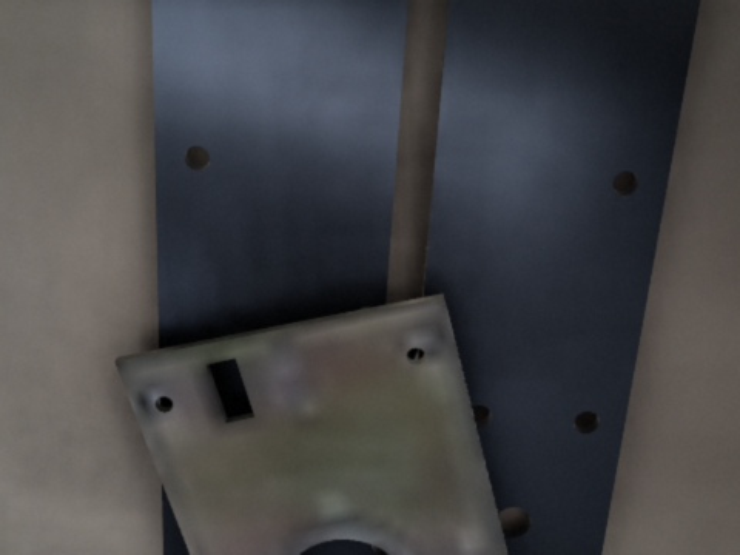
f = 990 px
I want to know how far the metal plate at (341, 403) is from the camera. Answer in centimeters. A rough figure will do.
About 15 cm.
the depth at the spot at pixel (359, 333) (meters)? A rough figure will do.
It's about 0.14 m away.
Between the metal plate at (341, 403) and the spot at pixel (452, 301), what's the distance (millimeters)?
Around 23 mm.
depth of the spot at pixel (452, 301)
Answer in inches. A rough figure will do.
6 in from the camera.
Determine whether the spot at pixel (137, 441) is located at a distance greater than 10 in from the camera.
no
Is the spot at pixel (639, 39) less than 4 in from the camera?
no
